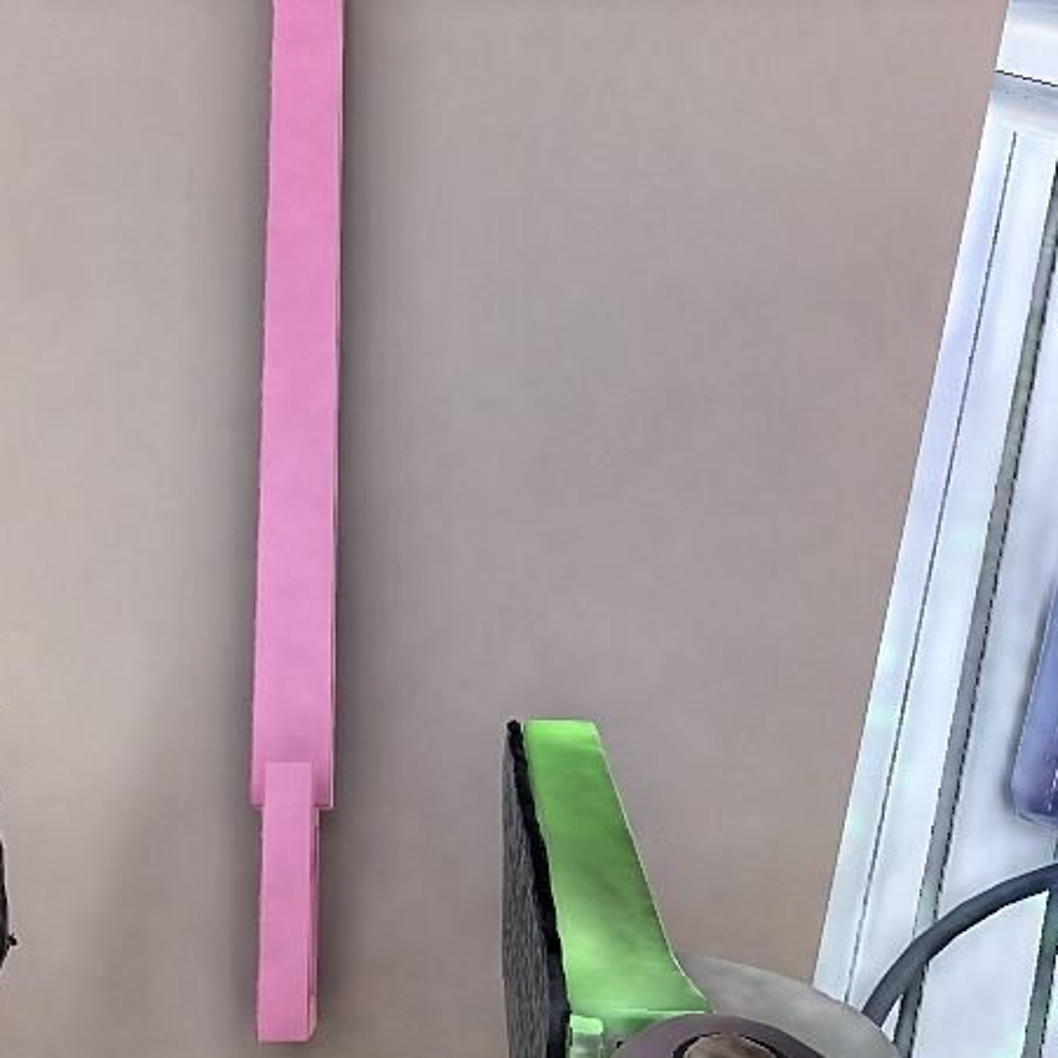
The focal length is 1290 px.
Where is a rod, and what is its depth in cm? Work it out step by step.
Pixel: (287, 353)
Edge pixels: (258, 519), (337, 521)
Apparent size = sqrt((337 - 258)**2 + (521 - 519)**2) = 79 px
Actual size ~ 1.0 cm
Distance = focal length * actual size / apparent size = 1290 * 1.0 / 79 = 16.3 cm
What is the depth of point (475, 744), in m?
0.17
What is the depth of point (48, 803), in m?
0.17
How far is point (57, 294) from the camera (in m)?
0.19
